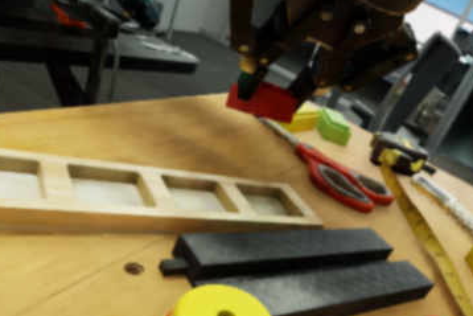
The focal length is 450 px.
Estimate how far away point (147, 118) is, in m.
0.368
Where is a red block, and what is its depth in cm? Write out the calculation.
Position in the image: (266, 97)
Endpoints: (257, 116), (267, 82)
Apparent size = sqrt((267 - 257)^2 + (116 - 82)^2) = 35 px
Real size ≈ 2.5 cm
Distance = focal length * real size / apparent size = 450 * 2.5 / 35 = 32.1 cm
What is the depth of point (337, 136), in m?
0.528
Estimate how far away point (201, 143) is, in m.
0.368
